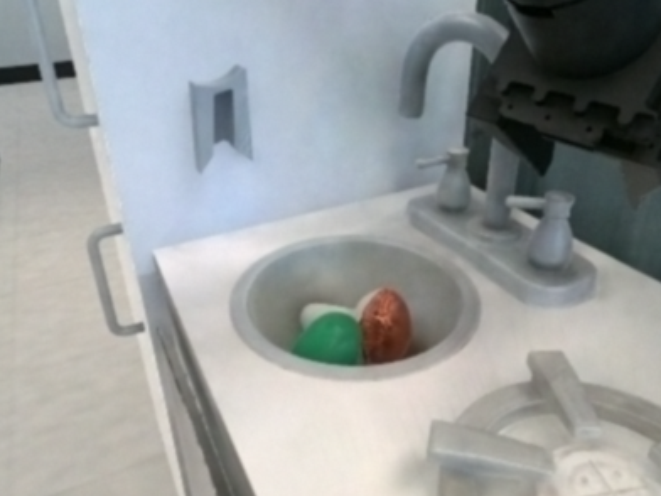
Can you see whether the spot at <430, 476> or the spout at <420, 59> is farther from the camera? -> spout at <420, 59>
How much distance separates the camera from the tap handle at <451, 194> in inches? -> 16.5
Seen from the camera, which is farther off, the spot at <235, 429> or the spot at <488, 243>? -> spot at <488, 243>
What distance is the spot at <245, 206> from the camera at in inches? -> 17.1
what depth is the spot at <287, 454> at
Answer in inches. -> 9.8
How far does the camera sit from the spot at <656, 211> in inches? -> 16.2
What's the camera's distance to the spot at <643, 16> in inches? -> 8.3
